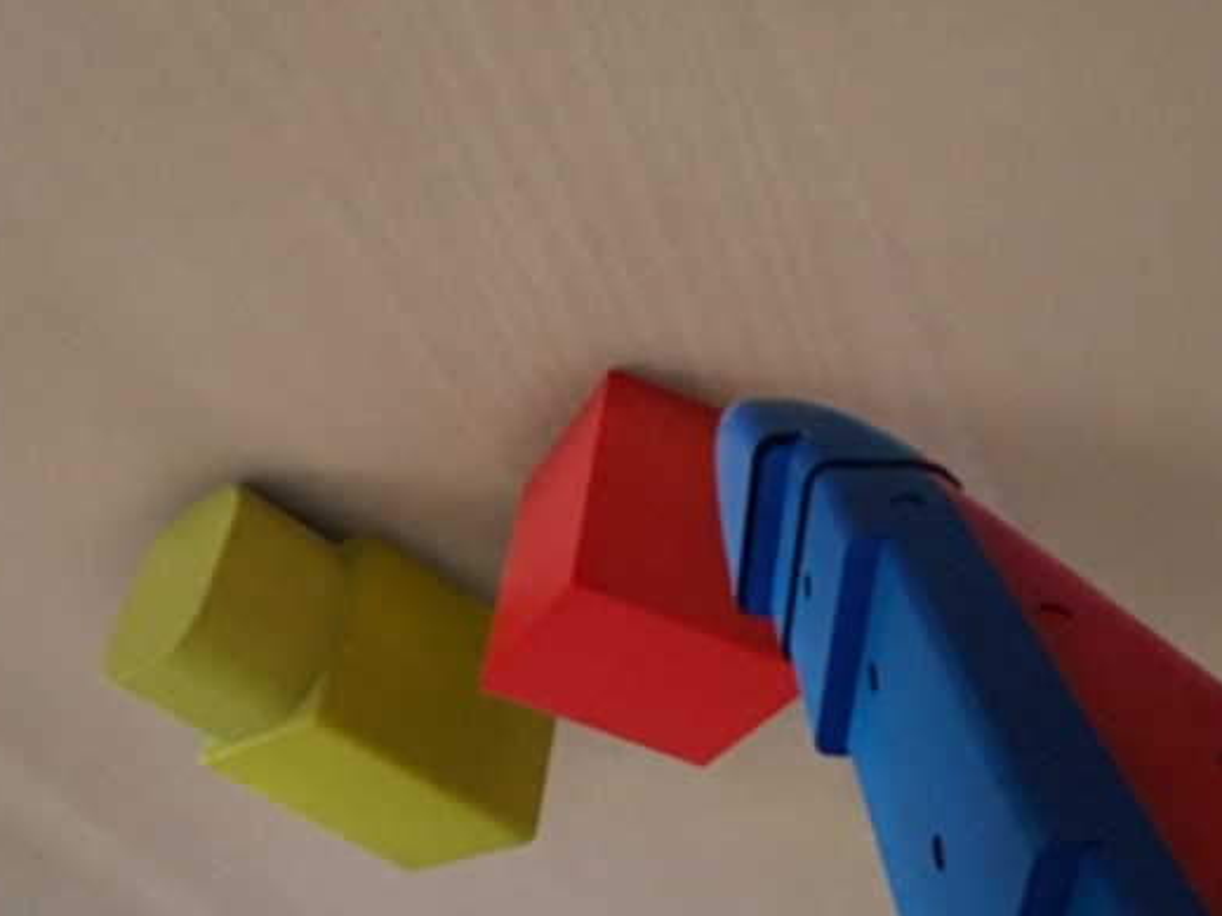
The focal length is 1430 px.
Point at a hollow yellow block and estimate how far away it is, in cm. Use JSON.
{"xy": [344, 669], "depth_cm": 19.6}
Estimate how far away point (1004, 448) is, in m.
0.17
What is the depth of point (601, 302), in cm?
16.4
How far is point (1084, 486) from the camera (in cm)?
17.0
